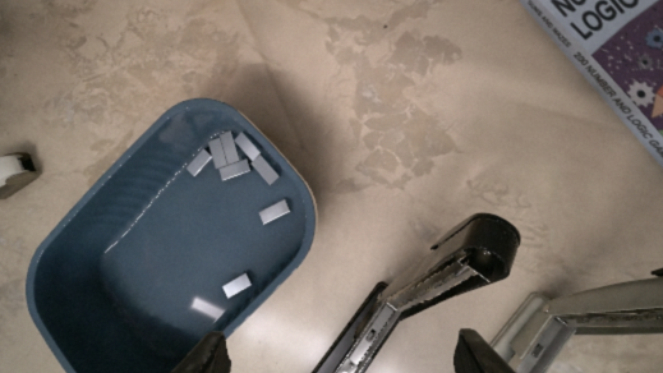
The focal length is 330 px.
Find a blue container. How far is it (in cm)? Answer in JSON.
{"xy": [160, 244], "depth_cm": 33.0}
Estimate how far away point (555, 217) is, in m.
0.279
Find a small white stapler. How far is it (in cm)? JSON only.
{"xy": [0, 174], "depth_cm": 33.2}
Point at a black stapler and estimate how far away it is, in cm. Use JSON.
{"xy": [450, 263], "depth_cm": 18.6}
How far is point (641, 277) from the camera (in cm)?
26.6
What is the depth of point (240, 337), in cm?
31.3
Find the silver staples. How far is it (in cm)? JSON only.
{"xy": [231, 157], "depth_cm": 31.9}
